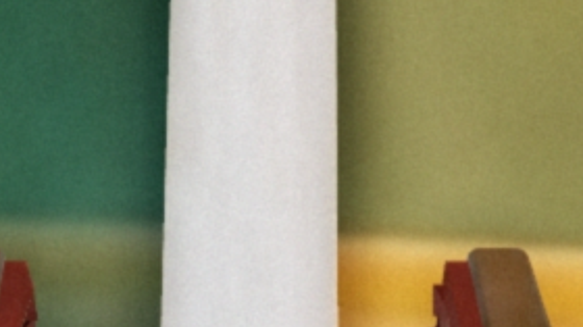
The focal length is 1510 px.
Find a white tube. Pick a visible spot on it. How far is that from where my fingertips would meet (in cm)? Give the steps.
Where the fingertips would meet: at (234, 325), depth ≈ 14.1 cm
White tube: at (248, 307), depth ≈ 14.2 cm
Forward = object depth − fingertip depth = 14.2 − 14.1 = 0.1 cm
Right of the fingertips ≈ 0.1 cm
Down from the fingertips ≈ -0.2 cm
Straight-line distance = √(forward² + right² + down²) = √(0.1² + 0.1² + (-0.2)²) = 0.2 cm
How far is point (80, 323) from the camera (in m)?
0.159
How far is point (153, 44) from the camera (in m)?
0.165
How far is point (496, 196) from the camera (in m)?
0.162
